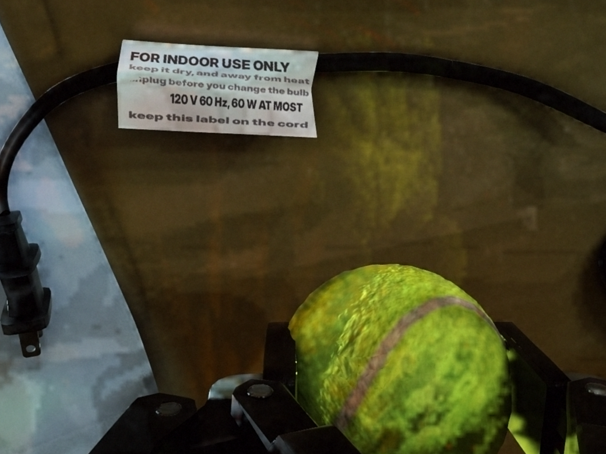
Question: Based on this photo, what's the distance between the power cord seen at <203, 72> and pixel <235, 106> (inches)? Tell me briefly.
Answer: ~0.6 inches

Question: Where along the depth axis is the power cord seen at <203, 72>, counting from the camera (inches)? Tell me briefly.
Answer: The power cord seen at <203, 72> sits about 7.3 inches away.

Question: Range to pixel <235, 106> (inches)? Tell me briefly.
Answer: Pixel <235, 106> sits about 7.3 inches away.

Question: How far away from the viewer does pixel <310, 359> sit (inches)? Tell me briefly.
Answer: Roughly 5.5 inches.

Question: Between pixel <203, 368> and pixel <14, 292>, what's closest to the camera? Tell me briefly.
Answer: Should be pixel <14, 292>.

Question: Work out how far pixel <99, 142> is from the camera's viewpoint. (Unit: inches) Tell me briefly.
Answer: Roughly 8.5 inches from the viewpoint.

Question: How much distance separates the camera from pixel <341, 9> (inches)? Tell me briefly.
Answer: I'd estimate 7.8 inches.

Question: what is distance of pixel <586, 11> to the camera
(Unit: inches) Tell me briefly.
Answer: Maybe 7.9 inches.

